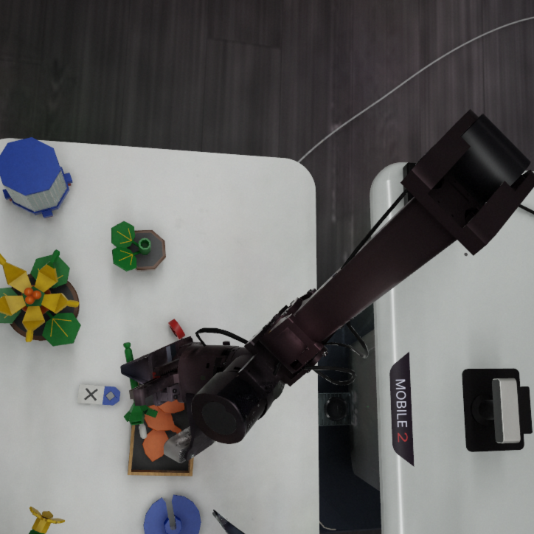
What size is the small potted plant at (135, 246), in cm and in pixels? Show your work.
True size ≈ 6.6 cm
Edges: (115, 246), (165, 246)
Apparent size = 165 − 115 = 50 px
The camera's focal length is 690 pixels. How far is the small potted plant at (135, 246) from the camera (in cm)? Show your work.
Depth = focal length × true size ÷ apparent size = 690 × 6.6 ÷ 50 = 91.1 cm
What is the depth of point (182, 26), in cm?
171.7
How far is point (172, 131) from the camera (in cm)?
166.6
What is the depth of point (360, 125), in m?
1.79
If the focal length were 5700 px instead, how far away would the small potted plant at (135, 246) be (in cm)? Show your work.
Depth = focal length × true size ÷ apparent size = 5700 × 6.6 ÷ 50 = 752.4 cm
